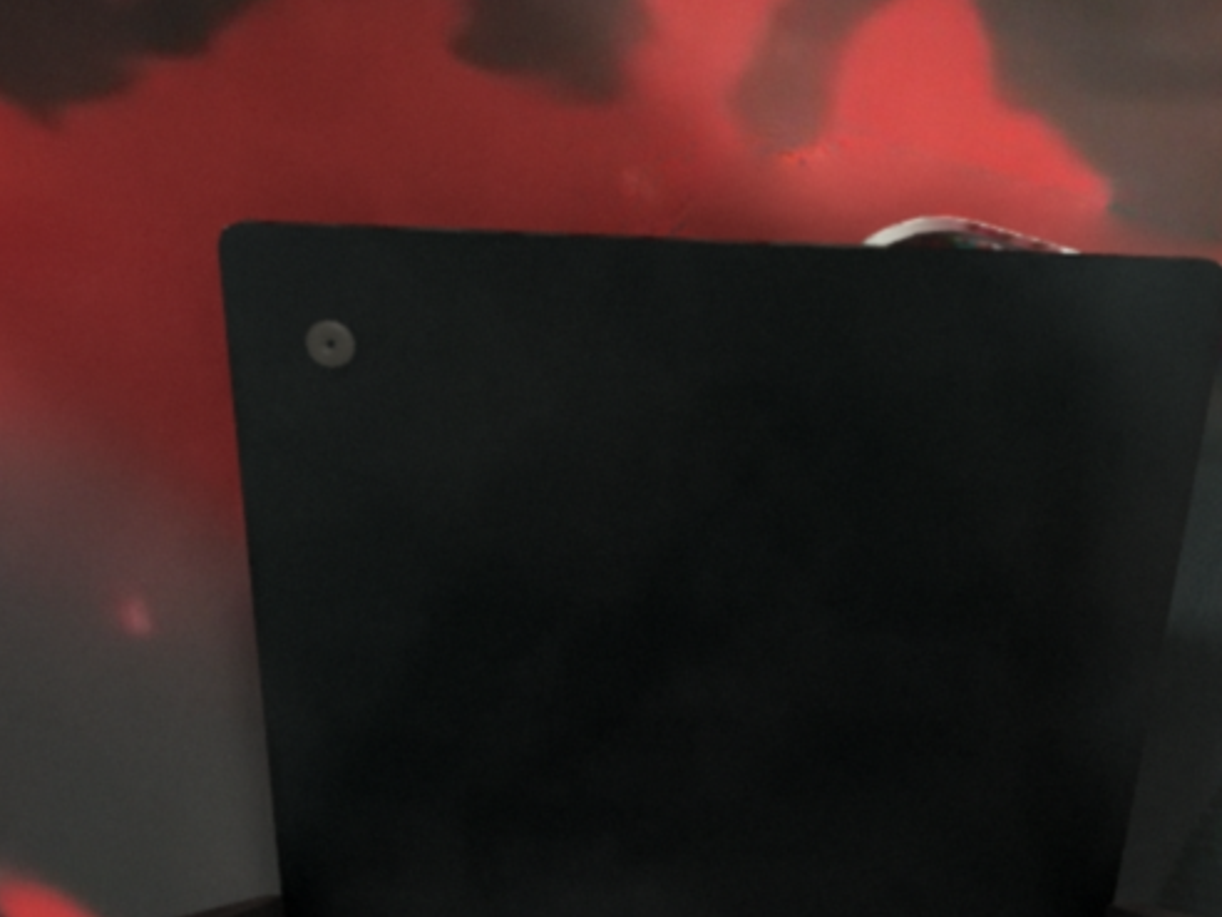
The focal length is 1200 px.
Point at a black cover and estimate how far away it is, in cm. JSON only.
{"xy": [863, 734], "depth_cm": 10.6}
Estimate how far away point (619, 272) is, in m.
0.09
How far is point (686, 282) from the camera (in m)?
0.09
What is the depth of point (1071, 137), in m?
0.15
